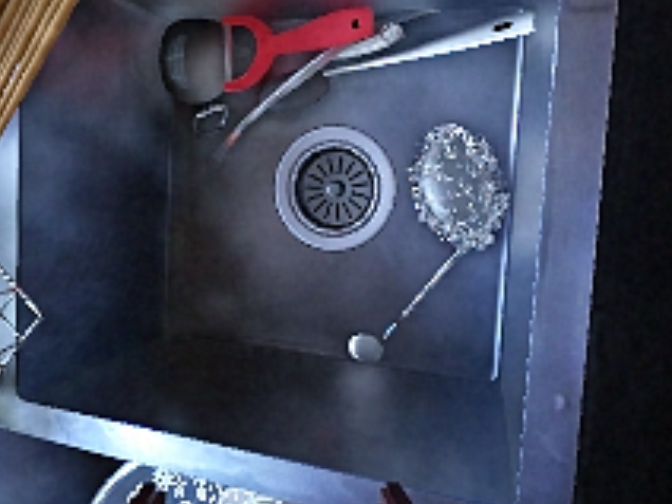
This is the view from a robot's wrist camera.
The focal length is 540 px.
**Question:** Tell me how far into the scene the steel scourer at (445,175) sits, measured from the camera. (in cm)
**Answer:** 43.3 cm

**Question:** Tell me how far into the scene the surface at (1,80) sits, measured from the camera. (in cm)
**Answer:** 32.2 cm

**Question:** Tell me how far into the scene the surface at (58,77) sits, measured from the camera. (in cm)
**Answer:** 36.2 cm

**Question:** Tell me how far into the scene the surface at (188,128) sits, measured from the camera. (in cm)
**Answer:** 50.8 cm

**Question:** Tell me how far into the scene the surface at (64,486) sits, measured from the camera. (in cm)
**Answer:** 49.8 cm

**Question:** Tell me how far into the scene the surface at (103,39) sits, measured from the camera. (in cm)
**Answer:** 40.2 cm

